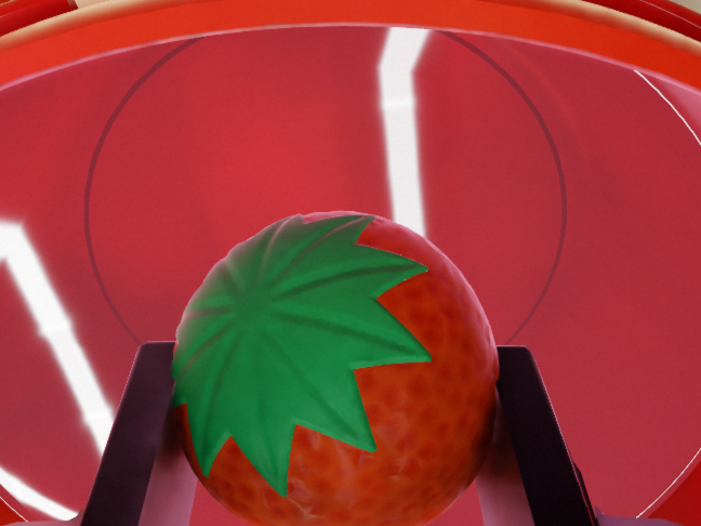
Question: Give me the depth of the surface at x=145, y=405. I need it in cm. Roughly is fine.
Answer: About 9 centimetres.

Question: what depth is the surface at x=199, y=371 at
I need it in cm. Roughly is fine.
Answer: About 9 centimetres.

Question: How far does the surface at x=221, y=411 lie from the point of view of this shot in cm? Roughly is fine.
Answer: About 9 centimetres.

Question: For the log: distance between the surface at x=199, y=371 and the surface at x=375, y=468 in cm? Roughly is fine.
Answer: About 2 centimetres.

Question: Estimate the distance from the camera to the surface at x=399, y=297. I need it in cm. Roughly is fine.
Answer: About 9 centimetres.

